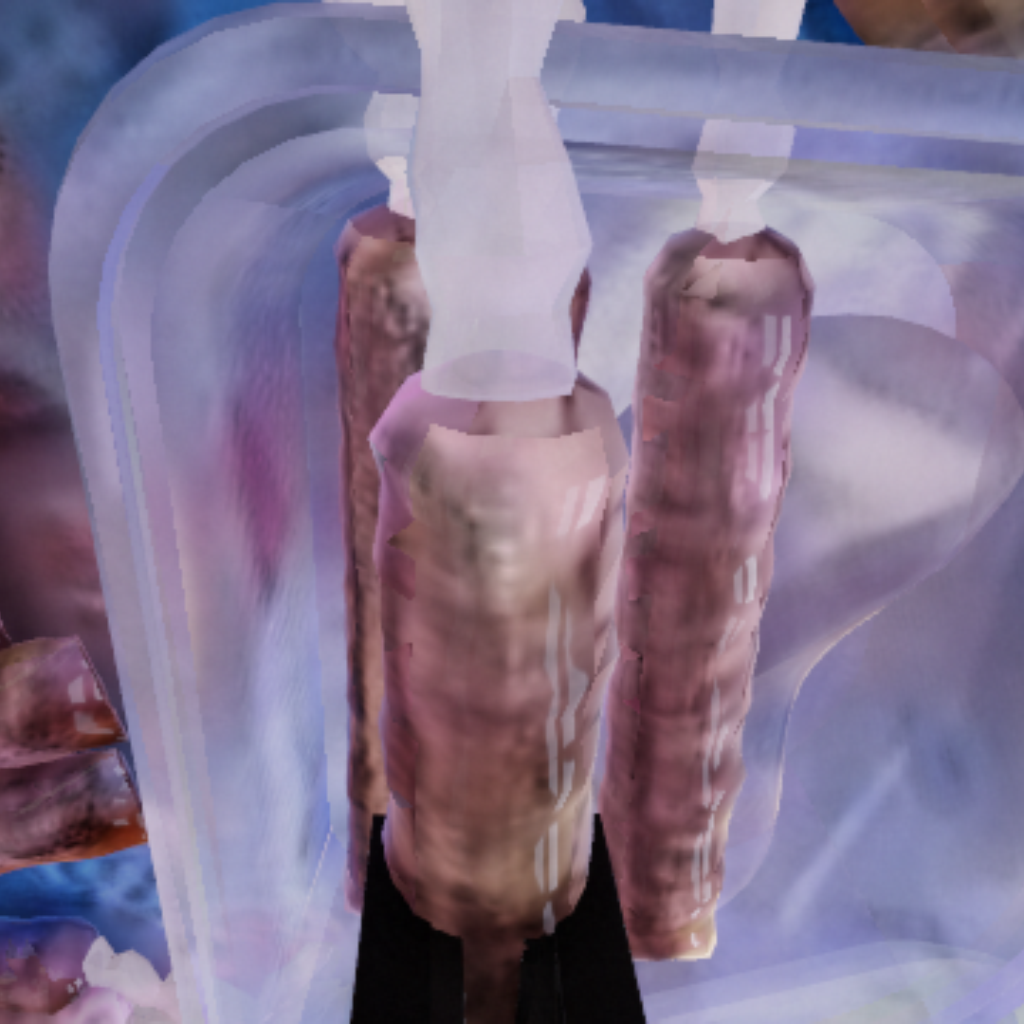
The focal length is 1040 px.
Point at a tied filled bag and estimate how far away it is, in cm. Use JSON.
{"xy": [465, 584], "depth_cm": 8.1}
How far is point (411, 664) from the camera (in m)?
0.087
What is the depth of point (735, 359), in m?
0.124
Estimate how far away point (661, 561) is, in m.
0.139
